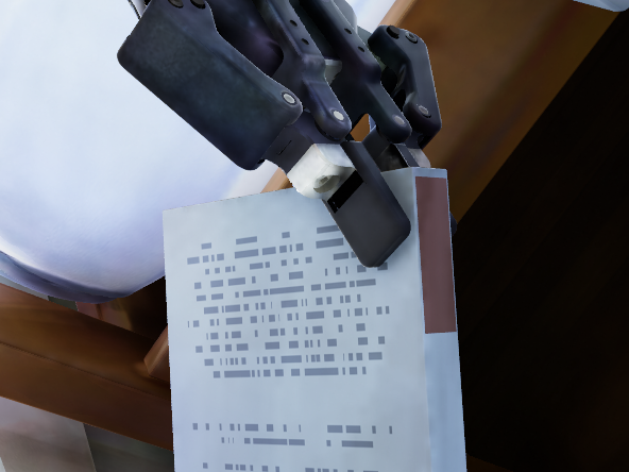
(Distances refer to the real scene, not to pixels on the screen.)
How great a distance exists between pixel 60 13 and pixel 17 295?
0.704 feet

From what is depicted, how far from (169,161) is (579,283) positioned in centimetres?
65.6

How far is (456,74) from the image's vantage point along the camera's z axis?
0.835m

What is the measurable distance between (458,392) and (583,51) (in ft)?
1.624

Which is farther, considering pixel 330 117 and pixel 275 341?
pixel 275 341

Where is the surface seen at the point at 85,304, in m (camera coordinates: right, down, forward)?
(-0.171, 0.051, 0.967)

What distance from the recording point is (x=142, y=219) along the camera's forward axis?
83.7cm

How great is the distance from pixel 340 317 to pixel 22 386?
467 millimetres

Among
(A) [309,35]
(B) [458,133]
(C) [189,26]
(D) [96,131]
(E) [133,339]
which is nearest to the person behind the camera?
(C) [189,26]

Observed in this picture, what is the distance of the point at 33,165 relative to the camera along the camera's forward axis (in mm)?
804

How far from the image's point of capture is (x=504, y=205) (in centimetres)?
150.0

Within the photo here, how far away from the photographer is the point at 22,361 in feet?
2.731

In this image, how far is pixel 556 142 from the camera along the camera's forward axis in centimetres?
146.7

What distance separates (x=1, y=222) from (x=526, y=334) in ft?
2.352

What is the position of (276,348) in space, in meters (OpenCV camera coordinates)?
(-0.013, 0.039, 0.448)

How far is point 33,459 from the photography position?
0.903 meters

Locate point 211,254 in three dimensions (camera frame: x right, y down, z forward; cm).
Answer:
(-3.7, 0.7, 47.3)

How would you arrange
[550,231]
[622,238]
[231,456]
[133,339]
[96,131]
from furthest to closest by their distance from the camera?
[550,231] → [622,238] → [133,339] → [96,131] → [231,456]

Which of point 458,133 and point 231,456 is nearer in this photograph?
point 231,456

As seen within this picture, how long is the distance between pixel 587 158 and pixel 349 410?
1044 mm

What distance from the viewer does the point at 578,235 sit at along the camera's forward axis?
4.546ft

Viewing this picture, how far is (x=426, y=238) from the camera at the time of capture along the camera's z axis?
40.6 cm

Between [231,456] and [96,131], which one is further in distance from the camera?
[96,131]
